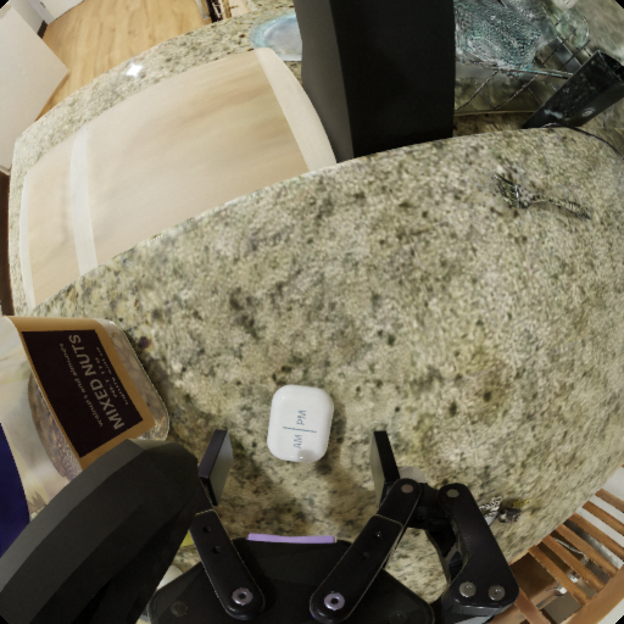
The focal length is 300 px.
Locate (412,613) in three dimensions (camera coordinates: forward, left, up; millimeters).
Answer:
(50, -28, -84)

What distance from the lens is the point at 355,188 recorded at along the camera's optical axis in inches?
9.01

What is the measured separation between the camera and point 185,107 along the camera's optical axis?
0.319 metres

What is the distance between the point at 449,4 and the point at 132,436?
439 millimetres

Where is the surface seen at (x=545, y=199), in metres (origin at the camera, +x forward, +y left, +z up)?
(0.223, -0.235, 0.113)

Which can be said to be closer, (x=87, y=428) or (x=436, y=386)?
(x=87, y=428)

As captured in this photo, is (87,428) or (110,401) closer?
(87,428)

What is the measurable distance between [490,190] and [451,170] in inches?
1.73

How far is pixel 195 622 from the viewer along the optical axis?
0.046 meters

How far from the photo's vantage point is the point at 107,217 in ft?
1.024

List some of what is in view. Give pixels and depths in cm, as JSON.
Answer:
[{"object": "pill box", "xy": [301, 414], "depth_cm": 20.1}, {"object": "wooden chair", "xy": [545, 540], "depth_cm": 43.6}]

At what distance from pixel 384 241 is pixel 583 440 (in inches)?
13.17

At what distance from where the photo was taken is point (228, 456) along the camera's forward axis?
141mm

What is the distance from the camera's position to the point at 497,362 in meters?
0.227

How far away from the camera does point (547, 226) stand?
0.233 metres

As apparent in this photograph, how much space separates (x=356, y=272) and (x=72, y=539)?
0.226 meters

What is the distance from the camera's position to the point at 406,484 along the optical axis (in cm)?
10.3

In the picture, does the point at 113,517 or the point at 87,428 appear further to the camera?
the point at 87,428
